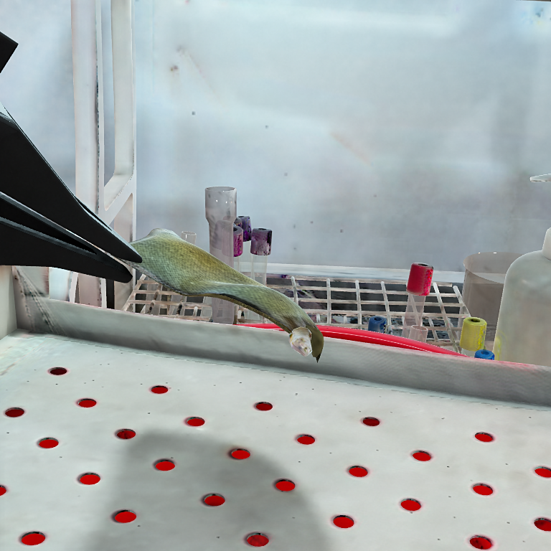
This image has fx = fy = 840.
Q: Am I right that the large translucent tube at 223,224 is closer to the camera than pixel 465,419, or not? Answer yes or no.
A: no
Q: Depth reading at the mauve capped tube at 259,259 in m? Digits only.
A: 0.648
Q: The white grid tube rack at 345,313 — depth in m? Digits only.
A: 0.623
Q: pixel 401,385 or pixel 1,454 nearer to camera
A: pixel 1,454
